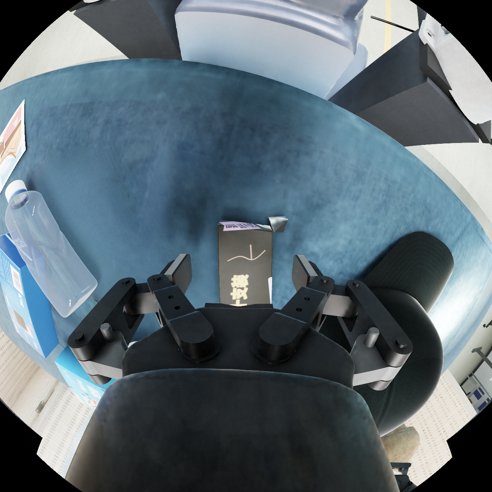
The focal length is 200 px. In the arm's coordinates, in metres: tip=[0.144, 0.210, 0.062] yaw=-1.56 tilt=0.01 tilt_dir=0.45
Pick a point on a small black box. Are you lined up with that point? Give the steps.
Small black box: at (248, 277)
Where the gripper would land: (242, 260)
Gap right in the image ≈ 0.006 m
Gap up in the image ≈ -0.016 m
Image right, in the arm's axes = (cos(yaw), sin(yaw)) = (cos(-1.56), sin(-1.56)) = (0.011, -1.000)
Image up, in the arm's axes = (-sin(yaw), cos(yaw)) = (1.000, 0.011)
Move = gap right * image right + gap up * image up = 0.006 * (0.011, -1.000) + (-0.016) * (1.000, 0.011) = (-0.016, -0.006) m
Goal = tip + move = (0.144, 0.210) + (-0.016, -0.006) = (0.128, 0.204) m
Length of the move = sqrt((-0.016)^2 + (-0.006)^2) = 0.017 m
Lined up (within 0.02 m)? 0.017 < 0.02, so yes
